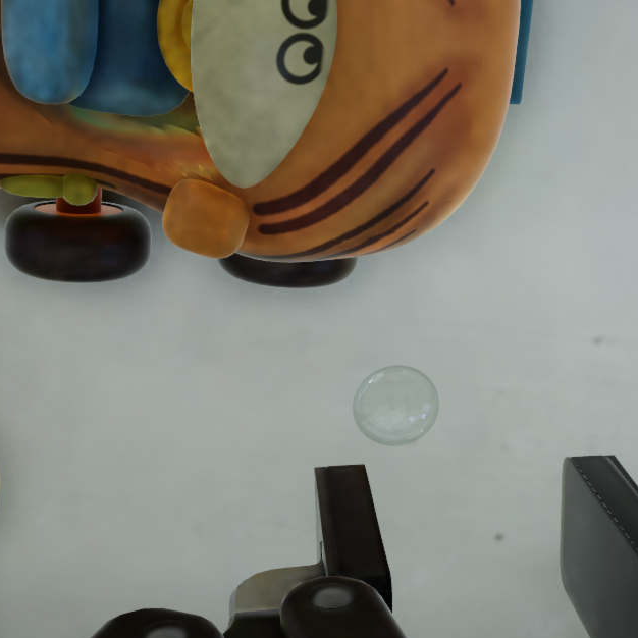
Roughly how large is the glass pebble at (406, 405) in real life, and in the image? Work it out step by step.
Physical span ≈ 1.9 cm
Edges: (352, 405), (439, 405)
Span in pixels = 439 - 352 = 87 px
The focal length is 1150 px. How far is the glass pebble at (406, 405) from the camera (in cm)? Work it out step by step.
Depth = focal length × physical span / span in pixels = 1150 × 1.9 / 87 = 25.1 cm
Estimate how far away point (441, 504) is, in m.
0.272
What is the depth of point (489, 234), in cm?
25.1
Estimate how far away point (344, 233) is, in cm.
19.5
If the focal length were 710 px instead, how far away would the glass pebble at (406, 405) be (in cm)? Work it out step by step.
Depth = focal length × physical span / span in pixels = 710 × 1.9 / 87 = 15.5 cm
